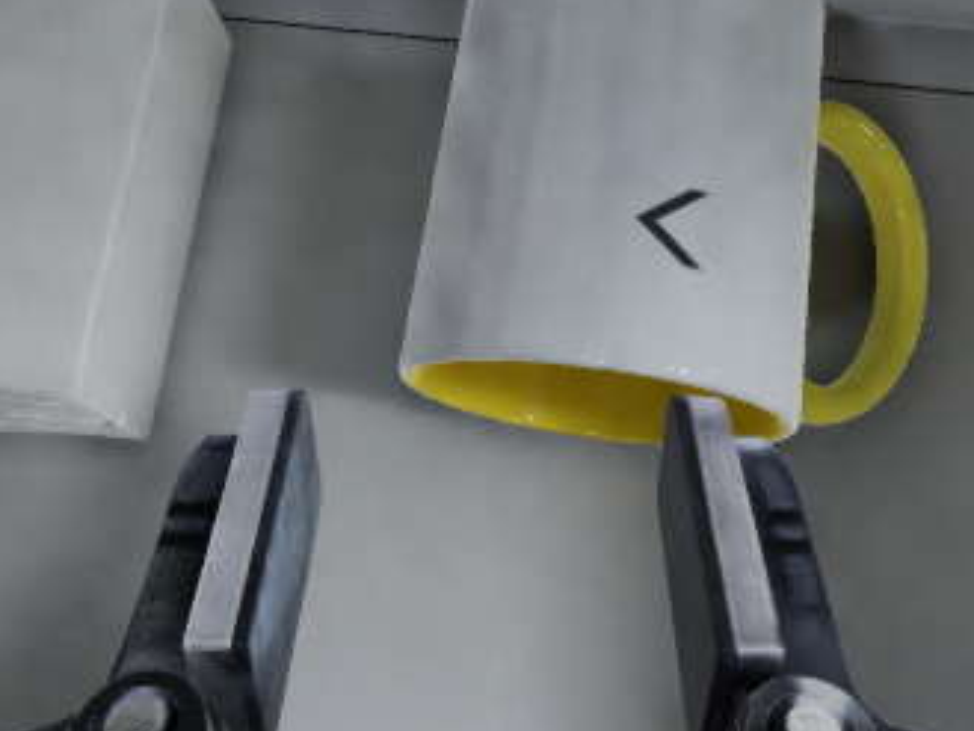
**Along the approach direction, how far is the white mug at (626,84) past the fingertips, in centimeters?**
About 8.1cm.

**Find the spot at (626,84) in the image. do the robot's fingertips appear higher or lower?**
Lower.

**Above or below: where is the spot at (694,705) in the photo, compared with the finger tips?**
Below.

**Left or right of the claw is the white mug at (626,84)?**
Right.

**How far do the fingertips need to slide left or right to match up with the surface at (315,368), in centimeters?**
Left: 4.5cm.

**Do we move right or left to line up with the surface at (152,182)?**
Left.

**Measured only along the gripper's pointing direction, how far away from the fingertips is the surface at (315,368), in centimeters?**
About 9.7cm.

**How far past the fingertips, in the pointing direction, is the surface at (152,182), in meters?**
About 0.107m.

